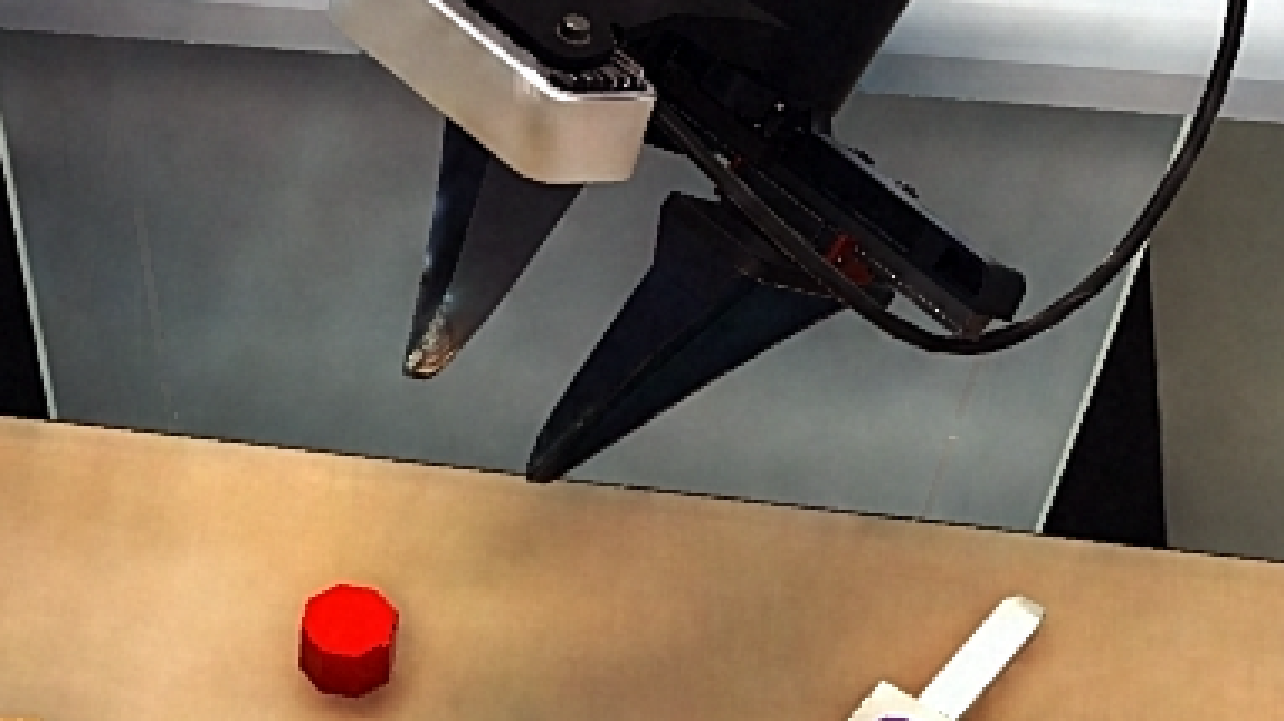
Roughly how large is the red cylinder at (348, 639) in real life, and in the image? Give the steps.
Real size ≈ 2.4 cm
Opposite edges: (341, 693), (355, 587)
Apparent size = √((355 - 341)² + (693 - 587)²) = 107 px
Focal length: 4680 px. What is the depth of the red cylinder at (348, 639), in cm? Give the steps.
Distance = focal length · real size / apparent size = 4680 · 2.4 / 107 = 105.0 cm
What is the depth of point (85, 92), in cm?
144.5
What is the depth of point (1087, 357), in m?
1.528
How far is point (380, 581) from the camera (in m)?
1.052
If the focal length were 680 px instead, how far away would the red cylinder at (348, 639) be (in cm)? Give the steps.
Distance = focal length · real size / apparent size = 680 · 2.4 / 107 = 15.3 cm
